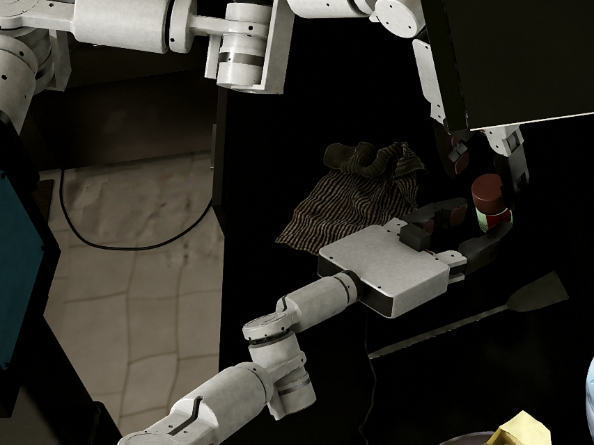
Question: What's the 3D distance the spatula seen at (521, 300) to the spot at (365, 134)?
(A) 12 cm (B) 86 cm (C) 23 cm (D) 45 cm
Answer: (D) 45 cm

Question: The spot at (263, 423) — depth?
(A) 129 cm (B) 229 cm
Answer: (B) 229 cm

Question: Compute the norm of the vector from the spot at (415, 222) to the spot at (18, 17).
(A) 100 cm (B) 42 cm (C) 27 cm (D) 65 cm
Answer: (D) 65 cm

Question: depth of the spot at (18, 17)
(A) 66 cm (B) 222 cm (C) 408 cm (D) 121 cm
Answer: (B) 222 cm

